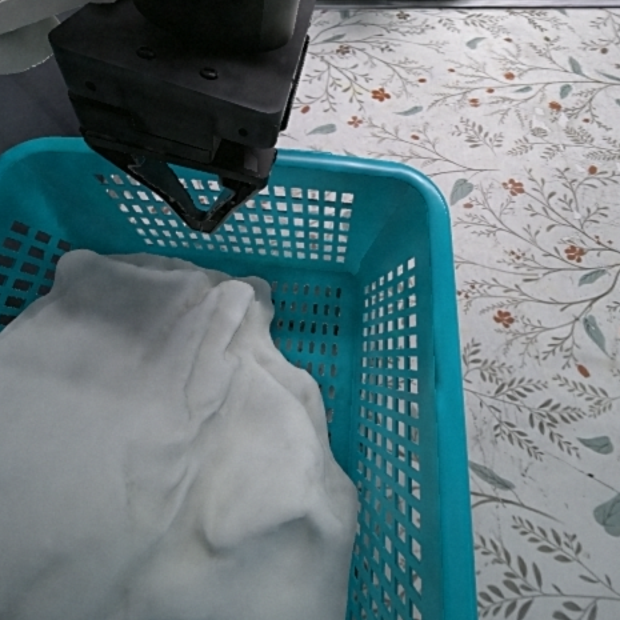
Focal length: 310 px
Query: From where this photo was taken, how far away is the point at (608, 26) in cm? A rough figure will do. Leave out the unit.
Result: 30
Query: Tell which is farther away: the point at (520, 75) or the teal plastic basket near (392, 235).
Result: point at (520, 75)
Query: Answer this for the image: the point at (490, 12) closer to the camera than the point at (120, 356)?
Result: No.
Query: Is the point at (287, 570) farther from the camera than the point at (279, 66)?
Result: Yes.
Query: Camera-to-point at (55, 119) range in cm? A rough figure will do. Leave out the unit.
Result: 25
